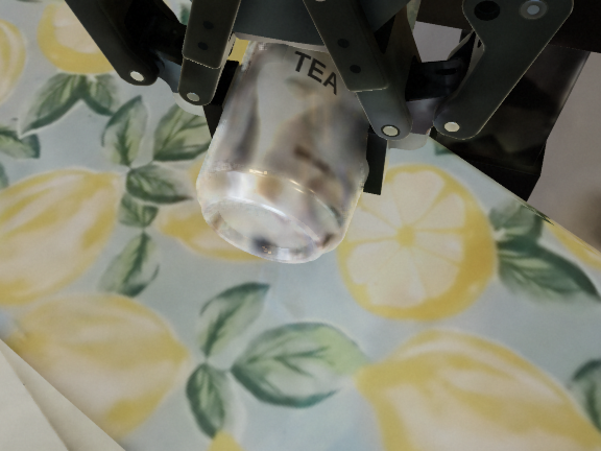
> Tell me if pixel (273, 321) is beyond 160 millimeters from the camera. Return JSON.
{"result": true}
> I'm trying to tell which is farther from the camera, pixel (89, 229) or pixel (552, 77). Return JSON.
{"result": "pixel (552, 77)"}
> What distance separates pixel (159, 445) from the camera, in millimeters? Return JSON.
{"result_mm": 257}
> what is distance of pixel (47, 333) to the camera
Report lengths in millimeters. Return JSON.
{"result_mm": 281}
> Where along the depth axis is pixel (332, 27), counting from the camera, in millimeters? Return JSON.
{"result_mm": 160}
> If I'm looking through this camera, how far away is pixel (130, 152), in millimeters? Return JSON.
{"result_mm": 327}
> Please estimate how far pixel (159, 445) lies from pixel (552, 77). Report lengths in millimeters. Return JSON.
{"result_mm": 351}
